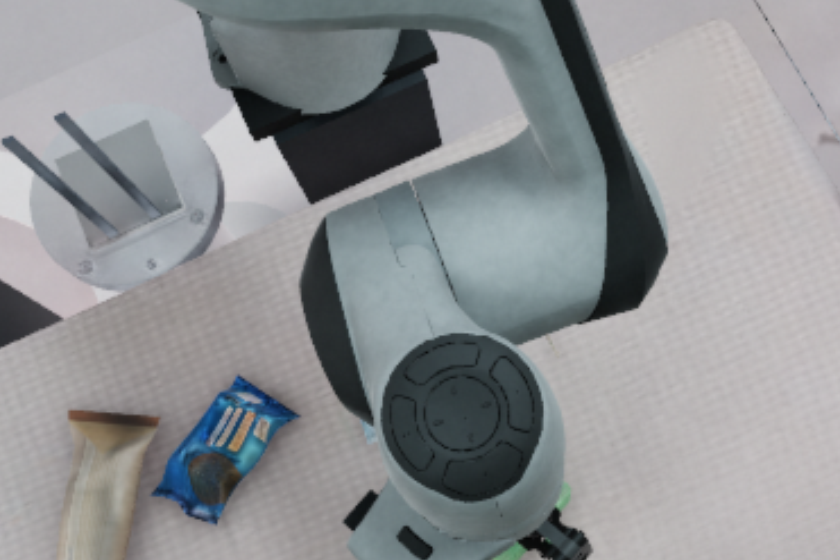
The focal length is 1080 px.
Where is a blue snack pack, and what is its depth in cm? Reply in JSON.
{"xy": [227, 447], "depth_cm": 84.2}
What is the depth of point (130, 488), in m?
0.843
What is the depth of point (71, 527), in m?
0.833
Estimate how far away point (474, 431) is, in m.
0.454
